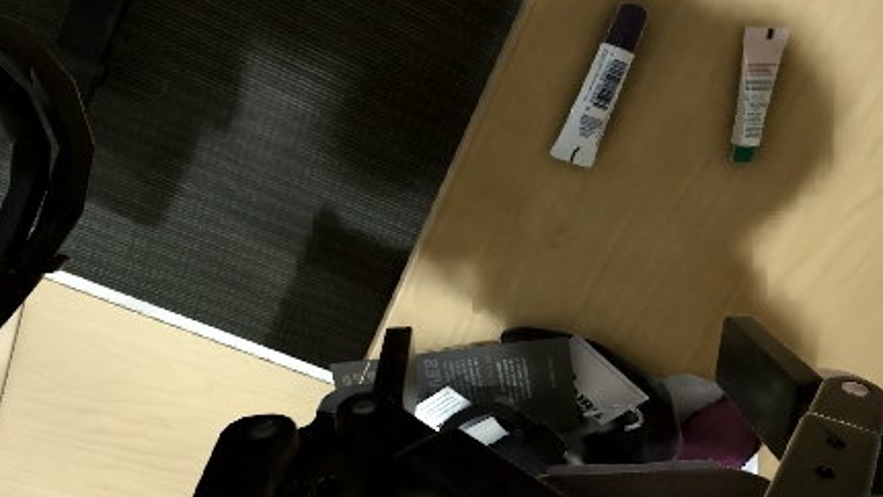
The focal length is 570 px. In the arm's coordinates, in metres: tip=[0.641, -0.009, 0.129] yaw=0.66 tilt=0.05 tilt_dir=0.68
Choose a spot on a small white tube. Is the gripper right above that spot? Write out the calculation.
Small white tube: pixel (758, 79)
Spot straight below the gripper: (494, 202)
Gap right in the image ≈ 0.144 m
Gap up in the image ≈ 0.064 m
Image right, in the arm's axes = (cos(yaw), sin(yaw)) = (cos(0.66), sin(0.66)) = (0.790, 0.613)
Image up, in the arm's axes = (-sin(yaw), cos(yaw)) = (-0.613, 0.790)
Move = gap right · image right + gap up · image up = 0.144 · (0.790, 0.613) + 0.064 · (-0.613, 0.790) = (0.075, 0.139) m
New position = tip + move = (0.641, -0.009) + (0.075, 0.139) = (0.716, 0.130) m
Distance to move = √(0.075² + 0.139²) = 0.158 m
Lined up (within 0.02 m)? 0.158 ≥ 0.02, so no
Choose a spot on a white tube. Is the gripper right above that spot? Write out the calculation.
White tube: pixel (596, 107)
Spot straight below the gripper: (494, 202)
Gap right in the image ≈ 0.055 m
Gap up in the image ≈ 0.053 m
Image right, in the arm's axes = (cos(yaw), sin(yaw)) = (cos(0.66), sin(0.66)) = (0.790, 0.613)
Image up, in the arm's axes = (-sin(yaw), cos(yaw)) = (-0.613, 0.790)
Move = gap right · image right + gap up · image up = 0.055 · (0.790, 0.613) + 0.053 · (-0.613, 0.790) = (0.011, 0.076) m
New position = tip + move = (0.641, -0.009) + (0.011, 0.076) = (0.652, 0.067) m
Distance to move = √(0.011² + 0.076²) = 0.077 m
Lined up (within 0.02 m)? 0.077 ≥ 0.02, so no
